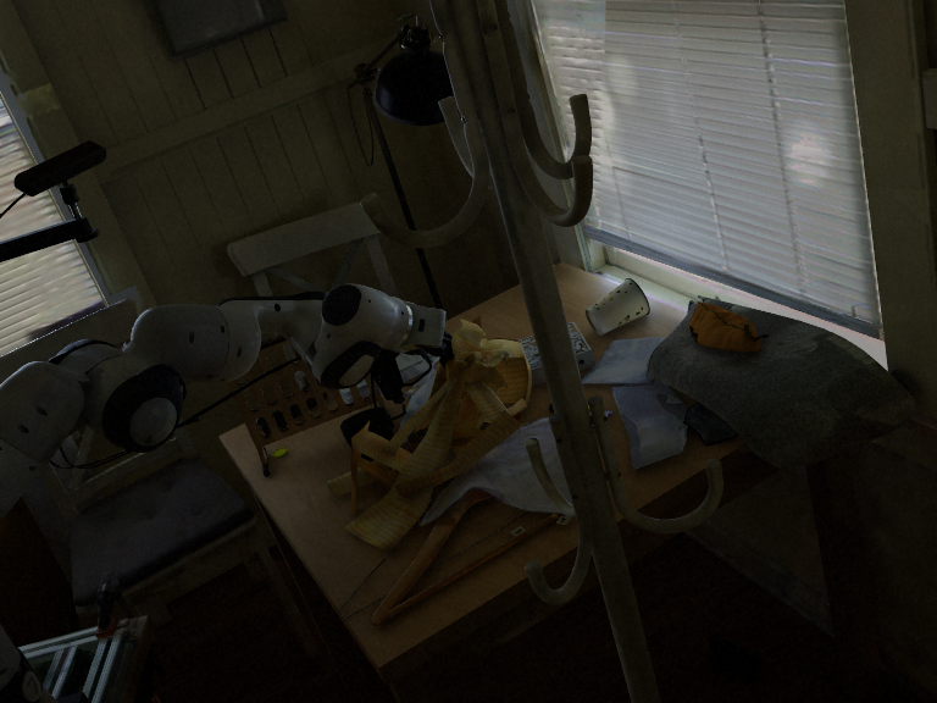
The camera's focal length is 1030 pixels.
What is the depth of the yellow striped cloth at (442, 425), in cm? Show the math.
Real size: about 46.2 cm
Opposite edges: (348, 530), (519, 341)
Size in the image = sqrt((519 - 348)^2 + (530 - 341)^2) = 255 px
Depth = focal length * real size / size in the image = 1030 * 46.2 / 255 = 186.6 cm
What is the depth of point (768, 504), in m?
2.24
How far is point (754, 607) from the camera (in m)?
2.34
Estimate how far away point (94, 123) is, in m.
2.56
